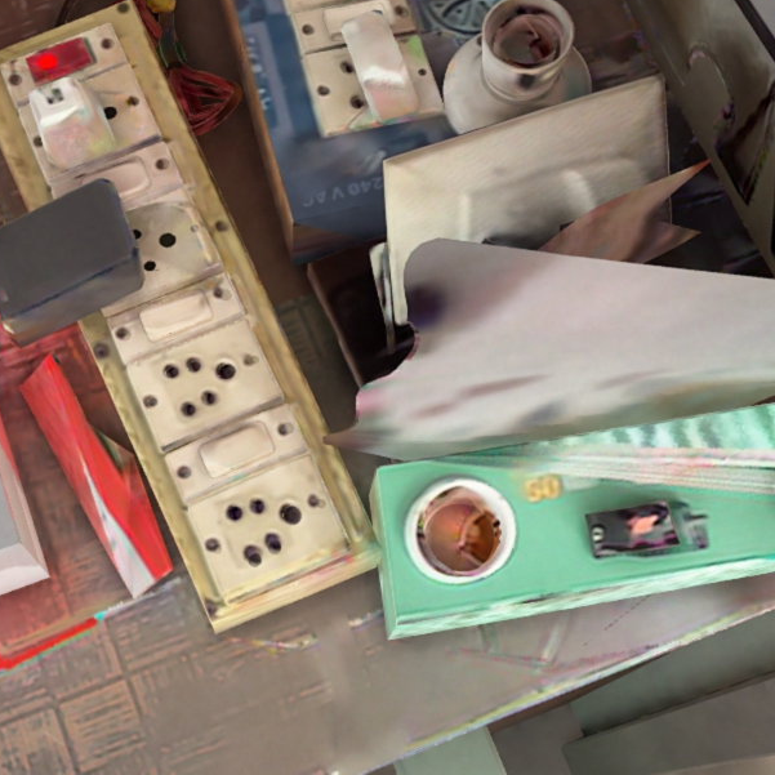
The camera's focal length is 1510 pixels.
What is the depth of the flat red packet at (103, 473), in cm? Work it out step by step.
Real span ≈ 11.3 cm
Opposite edges: (43, 360), (159, 579)
Span in the image = √((159 - 43)² + (579 - 360)²) = 248 px
Distance = focal length · real span / span in the image = 1510 · 11.3 / 248 = 68.8 cm
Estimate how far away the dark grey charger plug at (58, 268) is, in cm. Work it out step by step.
Real span ≈ 5.3 cm
Opposite edges: (30, 211), (83, 317)
Span in the image = √((83 - 30)² + (317 - 211)²) = 119 px
Distance = focal length · real span / span in the image = 1510 · 5.3 / 119 = 67.3 cm
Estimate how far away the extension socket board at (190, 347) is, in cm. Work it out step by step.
Real span ≈ 29.3 cm
Opposite edges: (50, 30), (301, 598)
Span in the image = √((301 - 50)² + (598 - 30)²) = 621 px
Distance = focal length · real span / span in the image = 1510 · 29.3 / 621 = 71.2 cm
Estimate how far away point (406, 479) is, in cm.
62.7
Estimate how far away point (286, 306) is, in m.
0.736
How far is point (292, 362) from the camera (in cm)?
67.5
